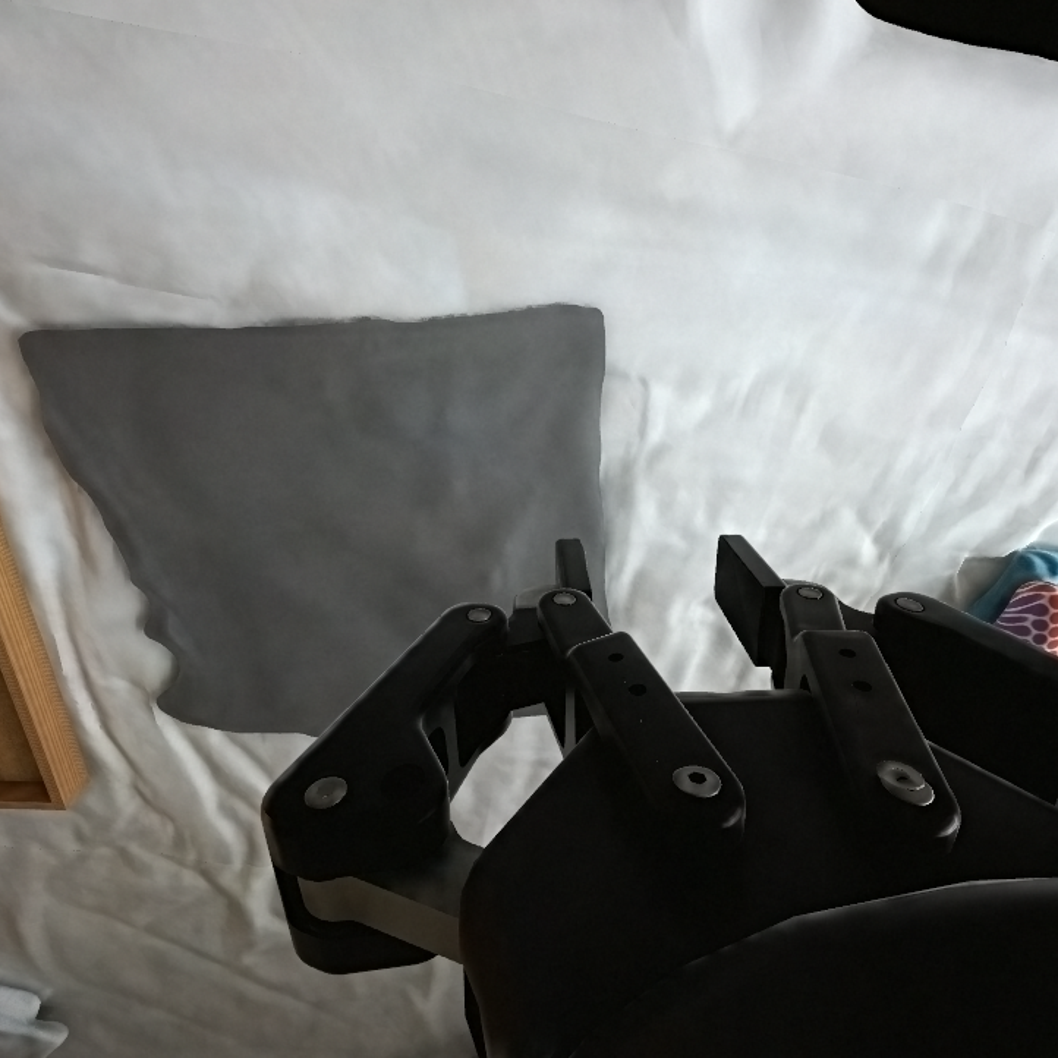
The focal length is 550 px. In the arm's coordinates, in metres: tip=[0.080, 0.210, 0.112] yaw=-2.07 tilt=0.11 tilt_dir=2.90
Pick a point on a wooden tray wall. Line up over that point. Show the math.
Wooden tray wall: pixel (30, 680)
Going straight down, the gripper lands at: (589, 413)
Error right in the picture: about -0.375 m
Error up in the picture: about -0.173 m
Picture right, in the arm's axes = (cos(yaw), sin(yaw)) = (cos(-2.07), sin(-2.07)) = (-0.479, -0.878)
Picture up, in the arm's axes = (-sin(yaw), cos(yaw)) = (0.878, -0.479)
Move = error right * picture right + error up * picture up = -0.375 * (-0.479, -0.878) + (-0.173) * (0.878, -0.479) = (0.028, 0.412) m
Goal = tip + move = (0.080, 0.210) + (0.028, 0.412) = (0.108, 0.622) m
Distance to move = sqrt(0.028^2 + 0.412^2) = 0.413 m
Lined up to begin with (within 0.02 m)? 0.413 >= 0.02, so no
